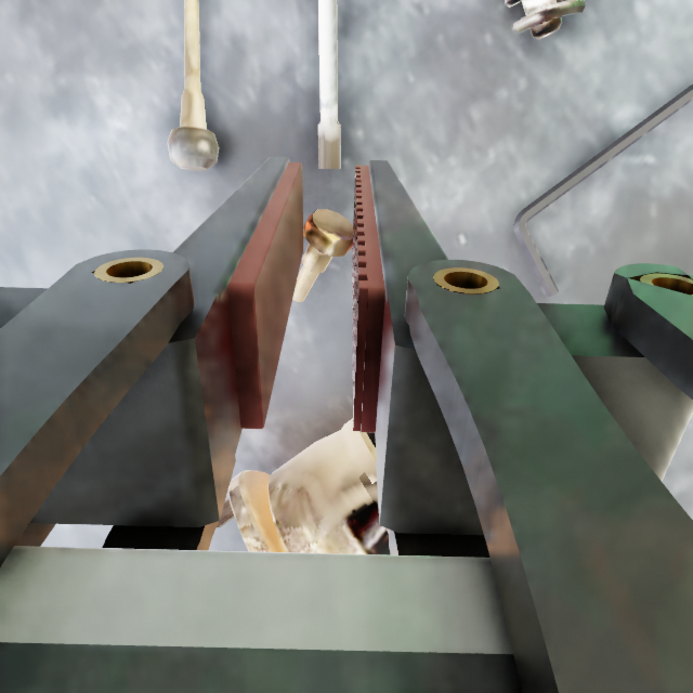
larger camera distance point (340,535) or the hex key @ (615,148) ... hex key @ (615,148)
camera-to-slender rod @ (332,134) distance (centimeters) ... 13.8
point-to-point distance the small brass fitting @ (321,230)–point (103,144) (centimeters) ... 7.2
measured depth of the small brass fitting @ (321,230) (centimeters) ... 12.0
